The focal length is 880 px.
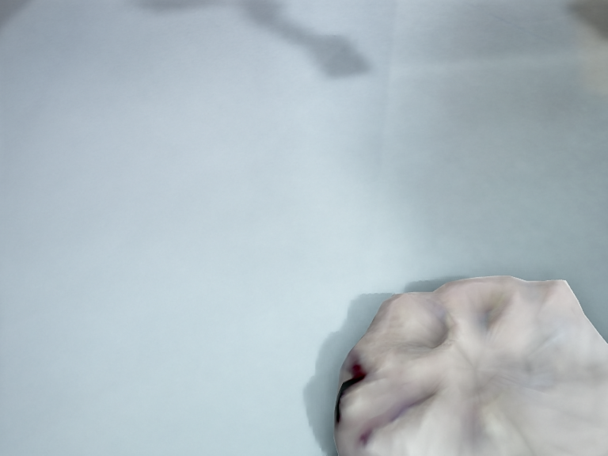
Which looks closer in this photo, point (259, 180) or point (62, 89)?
point (259, 180)

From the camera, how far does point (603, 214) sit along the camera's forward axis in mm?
261

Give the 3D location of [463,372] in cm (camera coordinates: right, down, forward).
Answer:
(3.8, 3.4, 20.6)

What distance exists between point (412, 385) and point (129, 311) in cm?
9.8

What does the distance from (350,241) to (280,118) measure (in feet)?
0.24

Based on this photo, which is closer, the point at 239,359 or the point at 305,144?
the point at 239,359

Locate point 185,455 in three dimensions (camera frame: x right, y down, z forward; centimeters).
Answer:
(-3.0, 5.8, 22.2)

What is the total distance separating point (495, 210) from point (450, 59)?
8.9cm

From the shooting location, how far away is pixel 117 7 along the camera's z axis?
41.6cm

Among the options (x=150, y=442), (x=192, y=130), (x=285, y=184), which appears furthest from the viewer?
(x=192, y=130)

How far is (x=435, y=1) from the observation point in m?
0.37

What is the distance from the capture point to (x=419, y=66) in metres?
0.34

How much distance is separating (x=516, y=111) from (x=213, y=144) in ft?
0.36

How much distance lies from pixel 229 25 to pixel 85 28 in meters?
0.07

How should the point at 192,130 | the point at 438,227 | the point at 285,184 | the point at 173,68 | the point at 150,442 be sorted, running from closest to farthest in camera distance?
the point at 150,442
the point at 438,227
the point at 285,184
the point at 192,130
the point at 173,68

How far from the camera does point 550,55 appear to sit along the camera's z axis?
1.074ft

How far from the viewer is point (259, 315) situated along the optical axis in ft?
0.83

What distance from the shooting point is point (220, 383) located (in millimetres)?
237

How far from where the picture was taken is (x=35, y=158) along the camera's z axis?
0.33 m

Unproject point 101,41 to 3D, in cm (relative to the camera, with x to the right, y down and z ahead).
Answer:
(-9.1, -8.4, 39.3)

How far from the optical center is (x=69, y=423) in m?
0.24

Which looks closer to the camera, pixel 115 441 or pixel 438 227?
pixel 115 441

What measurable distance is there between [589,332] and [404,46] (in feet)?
0.56
